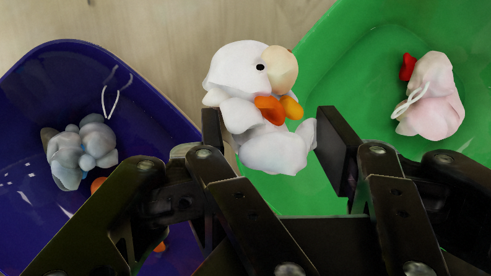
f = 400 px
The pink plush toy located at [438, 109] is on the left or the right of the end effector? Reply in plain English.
Going by the photo, right.

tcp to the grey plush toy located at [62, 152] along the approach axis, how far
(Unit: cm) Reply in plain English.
About 11.1 cm, forward only.

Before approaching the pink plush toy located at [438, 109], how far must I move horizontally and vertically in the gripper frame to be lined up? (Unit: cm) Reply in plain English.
To center the pink plush toy located at [438, 109] on the tool axis, the gripper moves 14.0 cm right and 3.5 cm down.

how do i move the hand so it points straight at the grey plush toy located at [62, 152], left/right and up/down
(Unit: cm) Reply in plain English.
13.3 cm left and 7.6 cm down in the tool frame.

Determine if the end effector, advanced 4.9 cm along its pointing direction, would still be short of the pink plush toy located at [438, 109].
Yes

